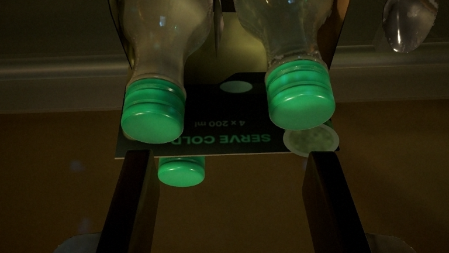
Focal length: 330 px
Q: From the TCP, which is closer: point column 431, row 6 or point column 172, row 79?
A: point column 172, row 79
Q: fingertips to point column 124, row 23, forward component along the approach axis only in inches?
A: about 3.1 inches
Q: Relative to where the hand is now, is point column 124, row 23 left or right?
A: left
